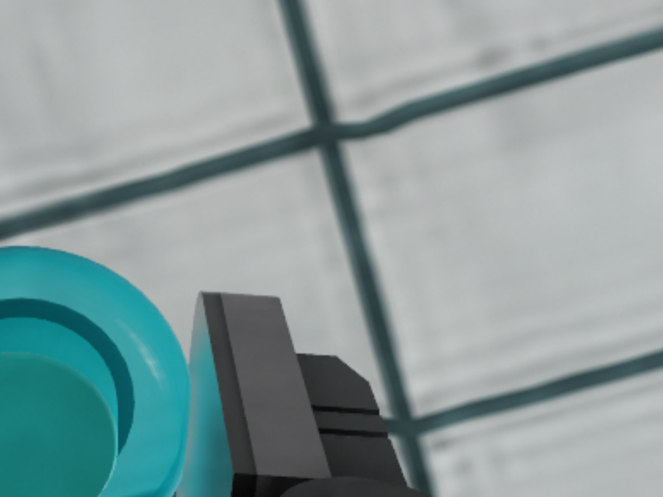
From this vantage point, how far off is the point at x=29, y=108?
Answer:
~201 mm
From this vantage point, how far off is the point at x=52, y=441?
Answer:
~149 mm
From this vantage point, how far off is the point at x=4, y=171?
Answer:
~203 mm
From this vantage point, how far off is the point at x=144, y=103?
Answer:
~202 mm
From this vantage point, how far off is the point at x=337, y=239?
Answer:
~211 mm
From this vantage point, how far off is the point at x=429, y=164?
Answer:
~209 mm
